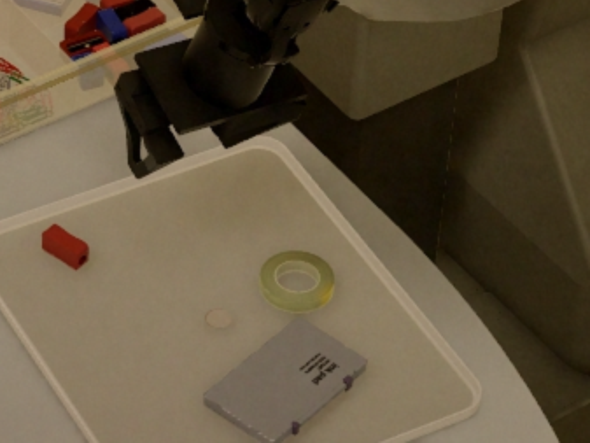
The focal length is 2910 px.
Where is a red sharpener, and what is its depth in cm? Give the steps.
Pixel: (63, 249)
Opposite edges: (43, 232), (87, 260)
Size in the image = sqrt((87 - 43)**2 + (260 - 232)**2) = 52 px
Actual size ~ 3.6 cm
Depth = focal length * actual size / size in the image = 2910 * 3.6 / 52 = 201.5 cm
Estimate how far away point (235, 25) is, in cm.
188.5
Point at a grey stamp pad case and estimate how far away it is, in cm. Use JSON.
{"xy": [270, 414], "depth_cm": 192.0}
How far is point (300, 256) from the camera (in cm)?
203.3
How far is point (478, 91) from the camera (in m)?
2.611
